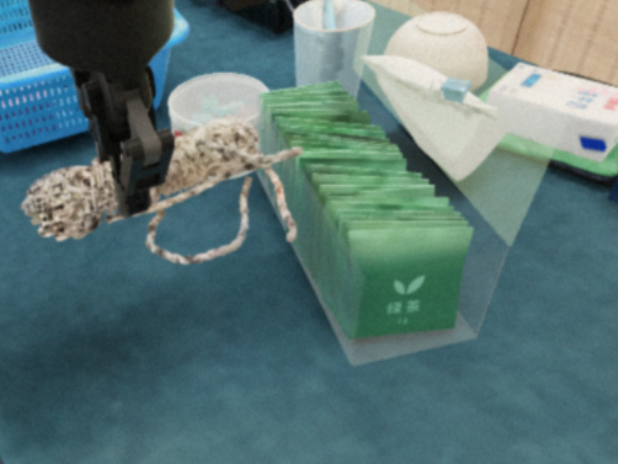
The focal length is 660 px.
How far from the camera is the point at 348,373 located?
49.5 centimetres

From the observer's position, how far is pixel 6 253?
55.9 centimetres

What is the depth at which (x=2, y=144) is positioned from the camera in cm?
65.5

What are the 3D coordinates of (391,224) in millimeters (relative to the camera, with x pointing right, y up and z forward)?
(53, 5, 487)

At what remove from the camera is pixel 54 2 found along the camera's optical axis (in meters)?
0.287

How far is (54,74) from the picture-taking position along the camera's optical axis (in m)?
0.604

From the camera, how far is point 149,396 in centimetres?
46.3

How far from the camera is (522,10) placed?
1466 millimetres

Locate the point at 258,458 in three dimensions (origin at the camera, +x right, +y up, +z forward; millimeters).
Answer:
(-36, -150, 437)

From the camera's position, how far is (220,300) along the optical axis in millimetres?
537

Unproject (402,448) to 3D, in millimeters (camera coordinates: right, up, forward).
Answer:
(56, -142, 454)

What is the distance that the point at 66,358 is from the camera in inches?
18.91

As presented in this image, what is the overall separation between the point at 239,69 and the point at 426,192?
0.388 m
